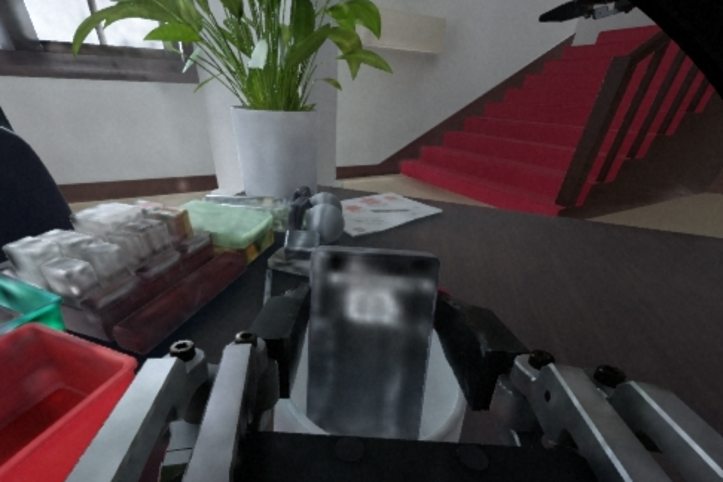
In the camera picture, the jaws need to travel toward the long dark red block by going down.
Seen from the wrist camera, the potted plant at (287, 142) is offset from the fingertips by 11.8 centimetres left.
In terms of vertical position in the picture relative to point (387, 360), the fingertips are further up.
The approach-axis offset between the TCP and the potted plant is 42.3 centimetres.
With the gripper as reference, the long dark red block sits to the left.
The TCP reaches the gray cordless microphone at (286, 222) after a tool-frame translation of 9.9 centimetres left, 1.8 centimetres down and 28.7 centimetres forward.
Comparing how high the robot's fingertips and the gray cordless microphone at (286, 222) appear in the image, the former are lower.
